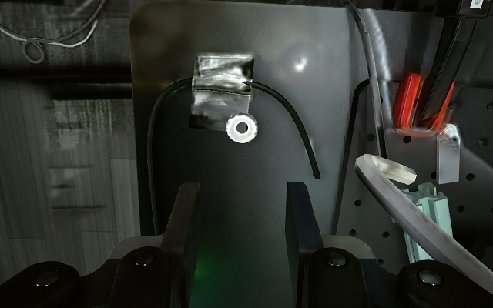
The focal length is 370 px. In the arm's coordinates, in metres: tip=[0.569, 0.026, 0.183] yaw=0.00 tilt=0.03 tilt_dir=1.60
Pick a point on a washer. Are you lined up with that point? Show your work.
Washer: pixel (247, 135)
Where the gripper would land: (245, 110)
Error right in the picture ≈ 0.002 m
Error up in the picture ≈ -0.018 m
Picture right, in the arm's axes = (cos(yaw), sin(yaw)) = (cos(0.00), sin(0.00)) = (1.000, 0.000)
Picture up, in the arm's axes = (-sin(yaw), cos(yaw)) = (0.000, 1.000)
Move = error right · picture right + error up · picture up = 0.002 · (1.000, 0.000) + (-0.018) · (0.000, 1.000) = (0.002, -0.018) m
New position = tip + move = (0.569, 0.026) + (0.002, -0.018) = (0.571, 0.008) m
Length of the move = √(0.002² + (-0.018)²) = 0.018 m
Lined up (within 0.02 m)? 0.018 < 0.02, so yes
